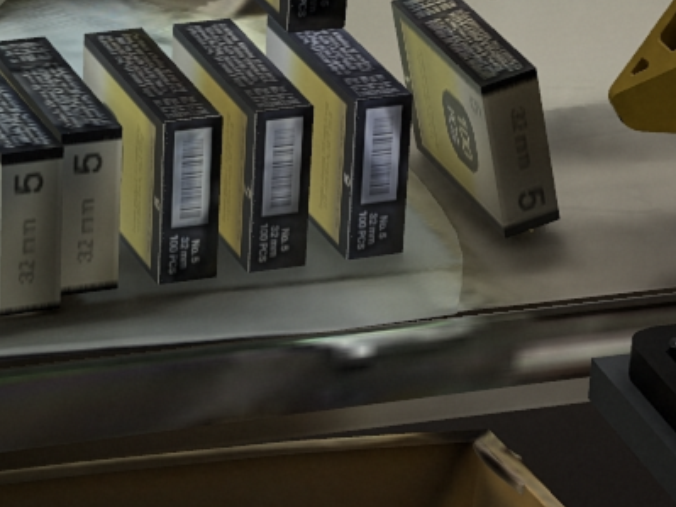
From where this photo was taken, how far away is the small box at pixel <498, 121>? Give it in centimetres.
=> 113.0 cm
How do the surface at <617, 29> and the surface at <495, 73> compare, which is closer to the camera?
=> the surface at <495, 73>
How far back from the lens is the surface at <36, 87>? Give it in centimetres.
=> 110.6 cm
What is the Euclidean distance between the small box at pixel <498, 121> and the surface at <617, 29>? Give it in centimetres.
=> 18.0 cm
